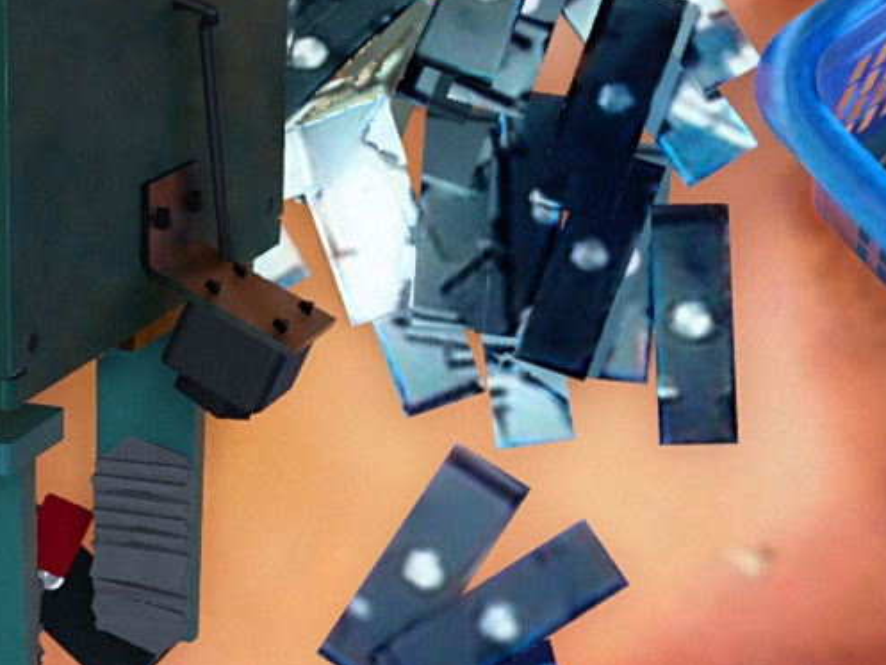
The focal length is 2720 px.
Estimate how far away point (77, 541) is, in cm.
67.8
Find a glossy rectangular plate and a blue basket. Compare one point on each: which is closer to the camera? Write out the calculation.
Glossy rectangular plate: at (712, 122), depth ~ 69.3 cm
Blue basket: at (858, 205), depth ~ 59.0 cm
Depths: 59.0 < 69.3
Closer to the camera: blue basket
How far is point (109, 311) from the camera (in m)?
0.537
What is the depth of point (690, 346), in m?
0.677
